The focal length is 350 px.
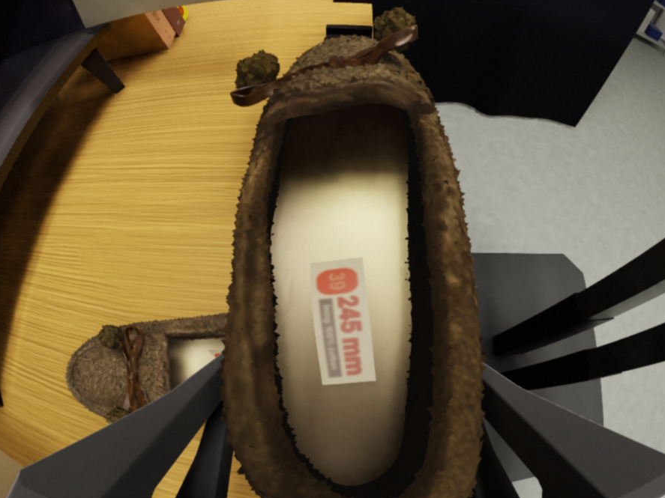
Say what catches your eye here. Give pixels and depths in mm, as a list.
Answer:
- brown plush slipper [345,273]: 122 mm

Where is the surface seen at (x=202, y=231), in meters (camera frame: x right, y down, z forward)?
(-0.134, -0.018, 0.339)

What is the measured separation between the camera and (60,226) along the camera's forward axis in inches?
13.68

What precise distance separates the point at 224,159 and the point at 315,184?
0.268m

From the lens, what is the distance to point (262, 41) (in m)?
0.487

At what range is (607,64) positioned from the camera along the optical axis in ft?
3.379

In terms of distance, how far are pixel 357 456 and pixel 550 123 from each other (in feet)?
6.129

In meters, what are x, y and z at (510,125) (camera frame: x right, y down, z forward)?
(0.832, -0.585, 1.414)

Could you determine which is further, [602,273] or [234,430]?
[602,273]

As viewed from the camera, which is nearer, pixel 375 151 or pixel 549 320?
pixel 375 151

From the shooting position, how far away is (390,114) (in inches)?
6.76

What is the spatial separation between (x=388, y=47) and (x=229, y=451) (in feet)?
0.461

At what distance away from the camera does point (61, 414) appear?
254 mm

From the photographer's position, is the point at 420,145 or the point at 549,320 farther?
the point at 549,320

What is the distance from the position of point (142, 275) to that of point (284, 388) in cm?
27.8

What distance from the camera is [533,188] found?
4.134 feet

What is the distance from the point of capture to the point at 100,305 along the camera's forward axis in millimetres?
305

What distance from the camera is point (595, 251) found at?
113.3 cm
